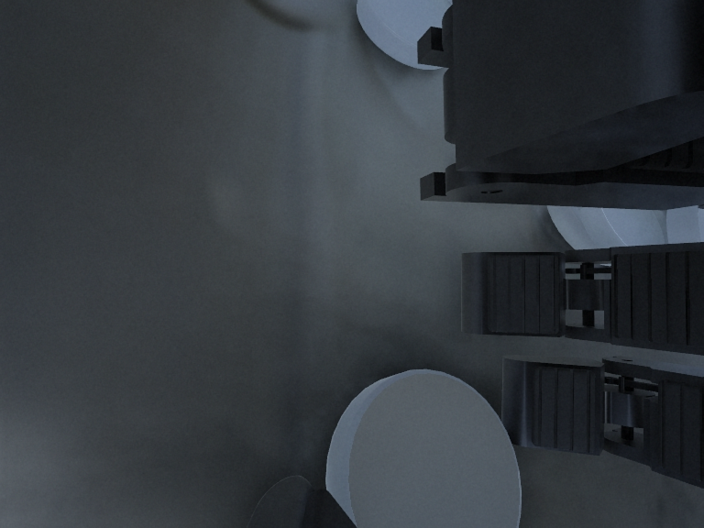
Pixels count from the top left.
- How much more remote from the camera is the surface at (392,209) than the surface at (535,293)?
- About 1.8 inches further away.
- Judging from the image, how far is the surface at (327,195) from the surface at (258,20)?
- 3.2 inches or so.
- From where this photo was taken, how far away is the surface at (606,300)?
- About 4.5 inches from the camera.
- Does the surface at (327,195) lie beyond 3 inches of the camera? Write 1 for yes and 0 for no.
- 1
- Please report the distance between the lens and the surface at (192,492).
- The surface at (192,492) sits about 4.1 inches away.
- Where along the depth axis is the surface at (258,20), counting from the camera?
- Its depth is about 6.9 inches.
